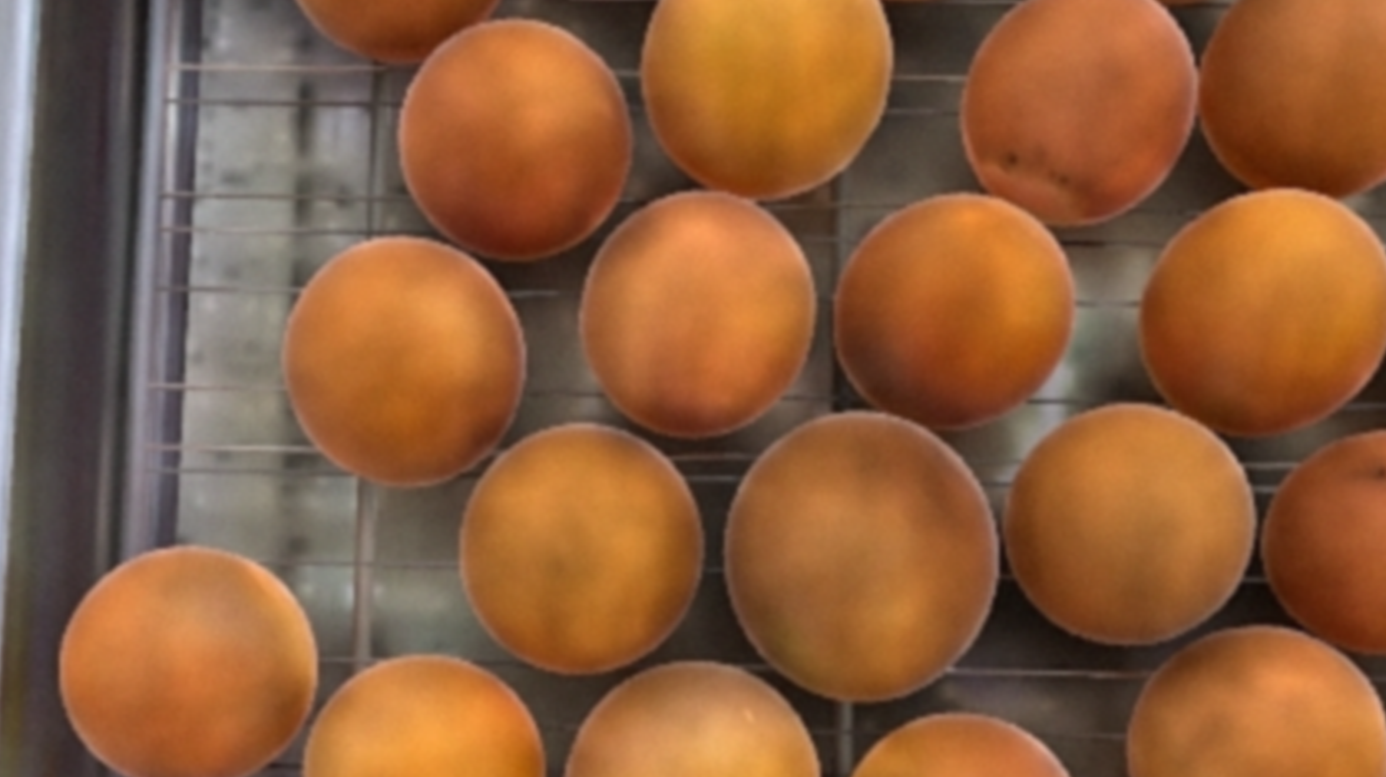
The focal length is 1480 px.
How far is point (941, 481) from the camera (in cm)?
21.1
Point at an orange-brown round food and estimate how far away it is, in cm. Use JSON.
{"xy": [908, 593], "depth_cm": 20.7}
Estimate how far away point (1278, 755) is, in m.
0.207
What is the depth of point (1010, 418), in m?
0.258
